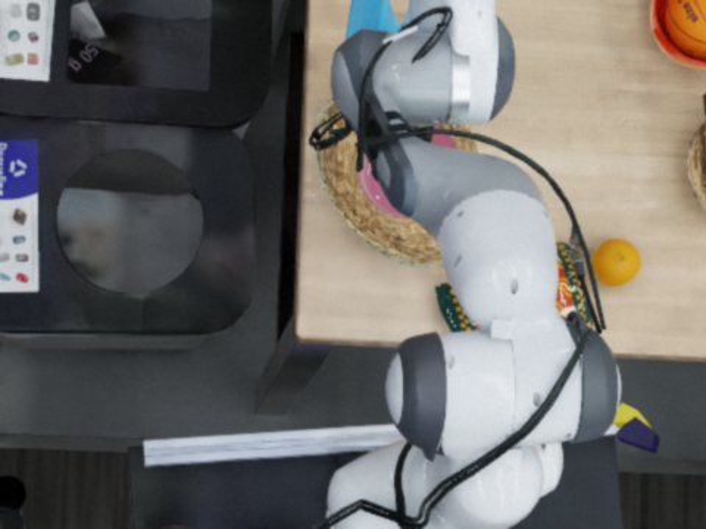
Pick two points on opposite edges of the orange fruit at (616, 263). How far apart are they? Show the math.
True span ≈ 5.5 cm
Edges: (605, 240), (626, 283)
Apparent span = √((626 - 605)² + (283 - 240)²) = 48 px
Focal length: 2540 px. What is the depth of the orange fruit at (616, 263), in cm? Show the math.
Distance = focal length × true span / apparent span = 2540 × 5.5 / 48 = 291.0 cm
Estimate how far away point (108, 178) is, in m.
3.67
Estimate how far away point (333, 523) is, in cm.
259.2
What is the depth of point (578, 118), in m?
3.01
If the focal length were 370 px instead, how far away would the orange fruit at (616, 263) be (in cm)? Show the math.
Distance = focal length × true span / apparent span = 370 × 5.5 / 48 = 42.4 cm
